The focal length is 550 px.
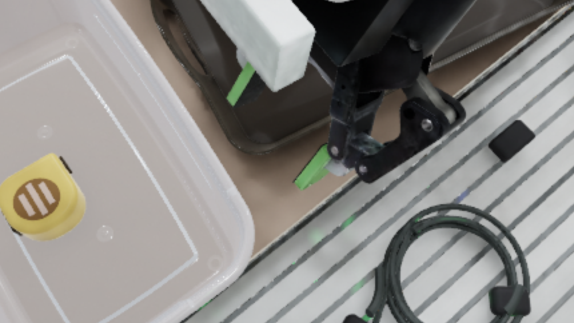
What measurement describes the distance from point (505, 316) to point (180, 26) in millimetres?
438

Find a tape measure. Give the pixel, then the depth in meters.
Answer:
(50, 202), 0.437 meters

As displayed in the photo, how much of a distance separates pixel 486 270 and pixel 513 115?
0.638 ft

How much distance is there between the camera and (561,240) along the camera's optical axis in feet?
1.981

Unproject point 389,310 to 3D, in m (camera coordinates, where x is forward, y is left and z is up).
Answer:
(0.580, -0.108, -0.157)

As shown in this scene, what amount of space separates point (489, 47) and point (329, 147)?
1.057 feet

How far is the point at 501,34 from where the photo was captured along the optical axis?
515 mm

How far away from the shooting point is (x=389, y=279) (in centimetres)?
57.5

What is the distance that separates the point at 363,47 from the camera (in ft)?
0.720

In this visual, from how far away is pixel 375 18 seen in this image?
7.86 inches

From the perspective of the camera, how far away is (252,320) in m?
0.577

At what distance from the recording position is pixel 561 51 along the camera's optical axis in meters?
0.685

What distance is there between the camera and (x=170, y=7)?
0.530 metres

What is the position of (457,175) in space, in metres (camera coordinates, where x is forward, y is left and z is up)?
(0.630, -0.198, -0.016)

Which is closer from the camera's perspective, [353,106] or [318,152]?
[353,106]

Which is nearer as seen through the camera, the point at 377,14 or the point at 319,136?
the point at 377,14

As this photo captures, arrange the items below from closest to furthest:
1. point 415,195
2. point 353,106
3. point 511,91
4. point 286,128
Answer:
point 353,106 → point 286,128 → point 415,195 → point 511,91
